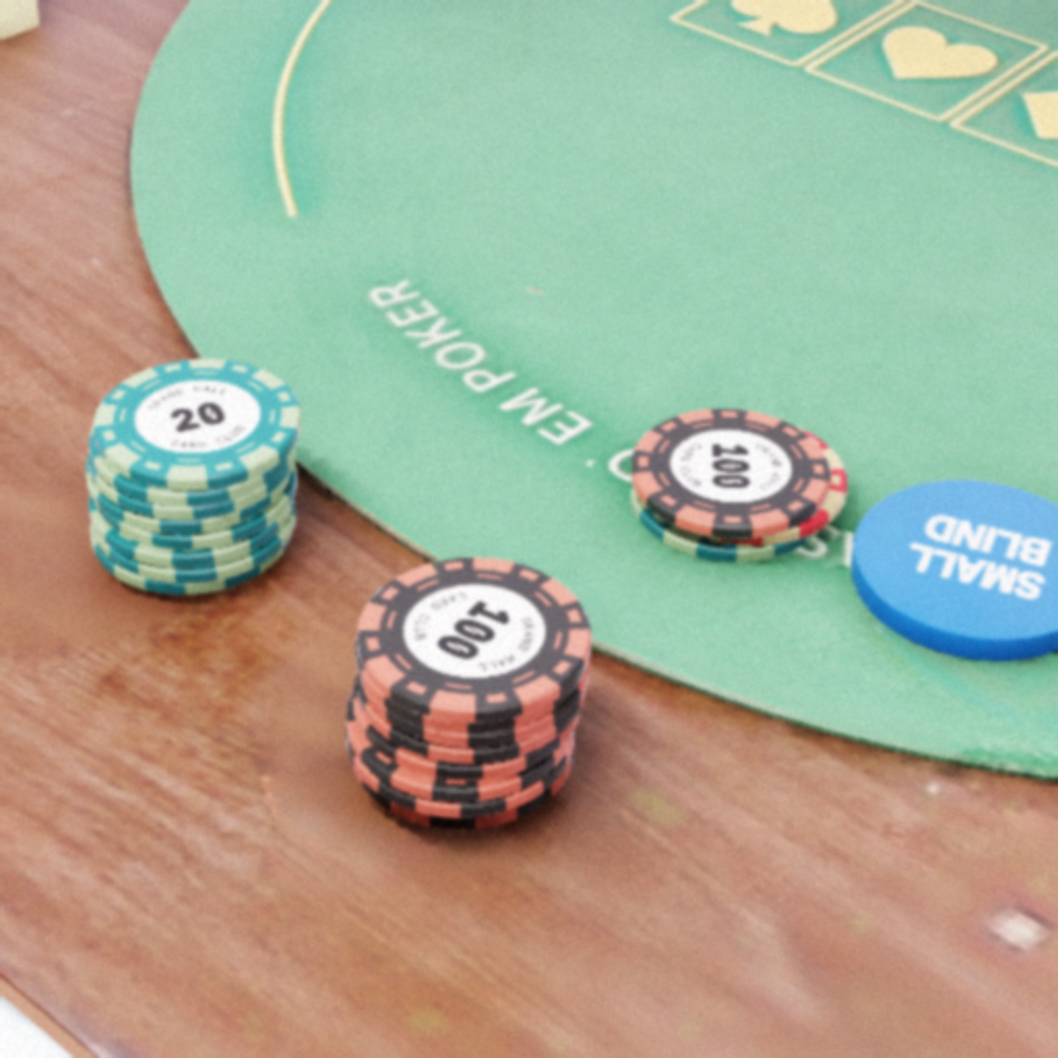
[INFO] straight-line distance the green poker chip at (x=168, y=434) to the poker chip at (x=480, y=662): 91 millimetres
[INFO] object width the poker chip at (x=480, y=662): 39 millimetres
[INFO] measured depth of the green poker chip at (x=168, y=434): 439 millimetres
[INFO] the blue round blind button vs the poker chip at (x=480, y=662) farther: the blue round blind button
